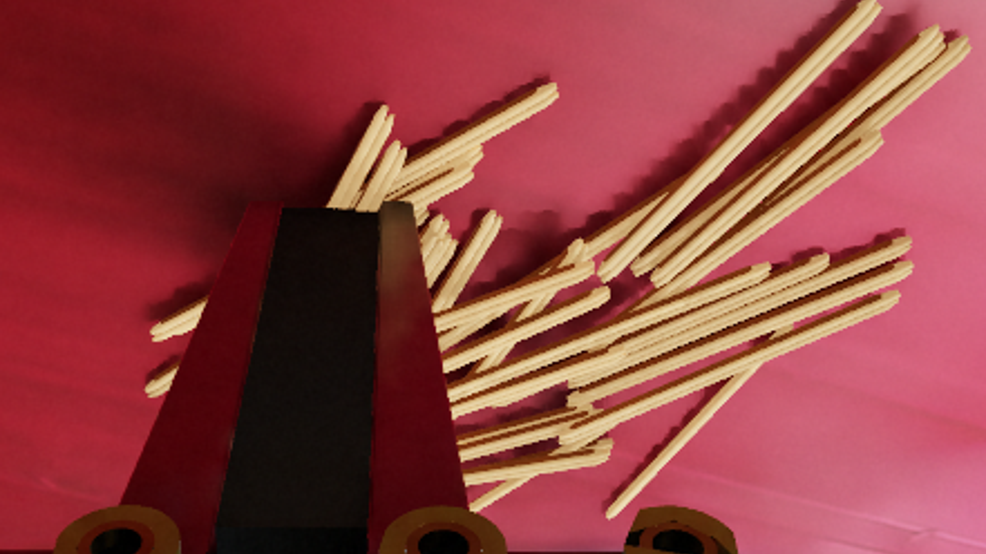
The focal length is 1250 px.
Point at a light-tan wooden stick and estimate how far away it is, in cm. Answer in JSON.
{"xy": [803, 153], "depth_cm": 16.5}
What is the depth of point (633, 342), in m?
0.194
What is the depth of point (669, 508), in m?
0.102
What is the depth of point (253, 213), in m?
0.167
